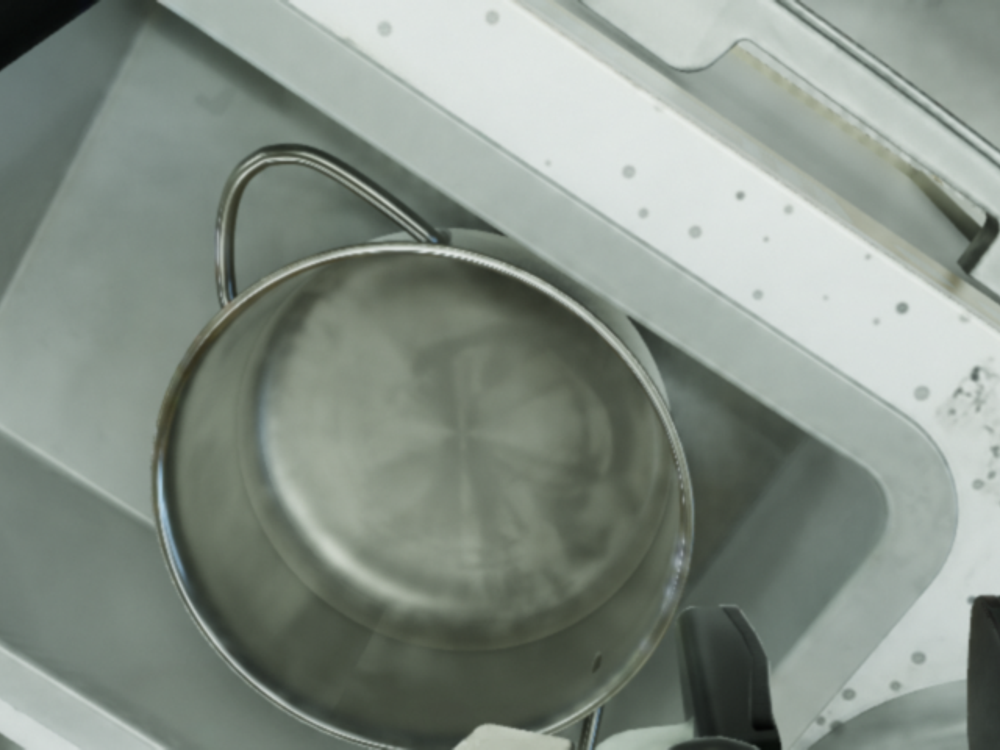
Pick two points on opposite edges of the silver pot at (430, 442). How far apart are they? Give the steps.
Real span ≈ 13.0 cm
Edge pixels: (175, 372), (677, 607)
Span in pixels = √((677 - 175)² + (607 - 372)²) = 554 px
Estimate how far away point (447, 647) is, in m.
0.373
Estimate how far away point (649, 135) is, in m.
0.276
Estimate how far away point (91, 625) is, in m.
0.350
